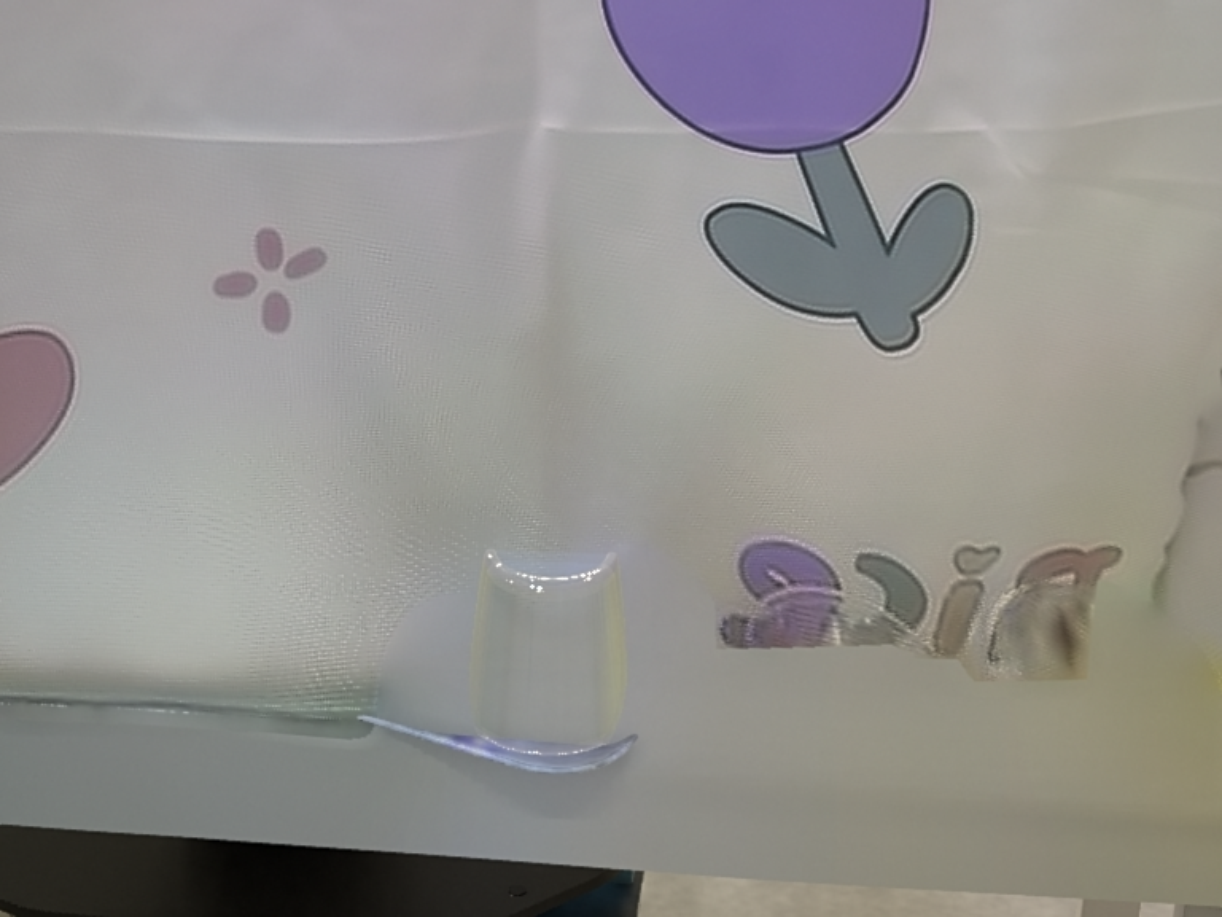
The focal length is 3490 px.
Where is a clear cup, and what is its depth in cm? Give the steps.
Pixel: (535, 615)
Edges: (546, 754), (551, 552)
Apparent span = sqrt((551 - 546)^2 + (754 - 552)^2) = 202 px
True span ≈ 9.5 cm
Distance from the camera = focal length * true span / apparent span = 3490 * 9.5 / 202 = 164.1 cm
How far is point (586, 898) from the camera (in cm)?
255.4
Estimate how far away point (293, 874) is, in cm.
236.4
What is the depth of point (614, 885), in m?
2.569
